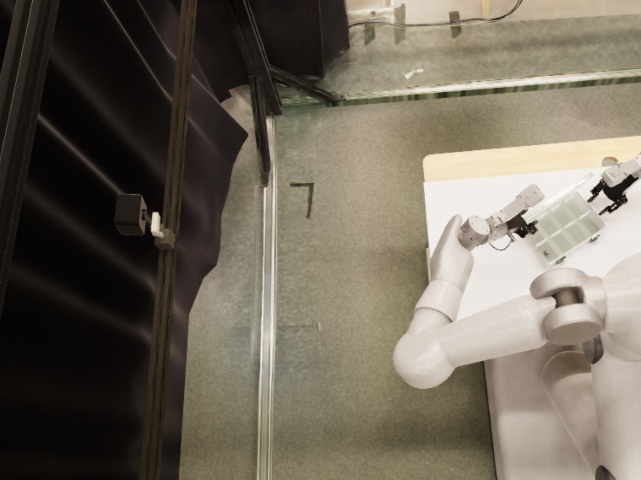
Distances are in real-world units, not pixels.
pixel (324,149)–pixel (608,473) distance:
1.76 metres.
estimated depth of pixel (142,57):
1.93 metres.
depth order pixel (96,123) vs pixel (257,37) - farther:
Pixel (257,37).
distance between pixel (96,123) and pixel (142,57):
0.46 metres.
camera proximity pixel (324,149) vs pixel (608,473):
Pixel (608,473).
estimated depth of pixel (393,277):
2.39 metres.
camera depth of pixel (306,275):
2.45 metres.
